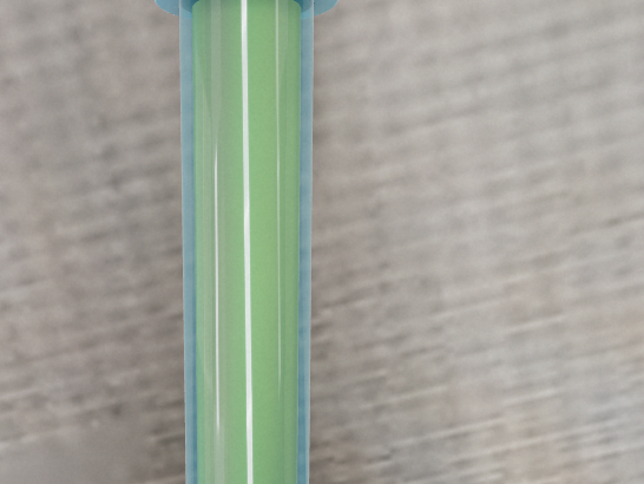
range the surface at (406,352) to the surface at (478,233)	4.2 cm
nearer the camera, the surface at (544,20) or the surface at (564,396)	the surface at (544,20)
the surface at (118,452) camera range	21.8 cm
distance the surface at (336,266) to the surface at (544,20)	8.7 cm
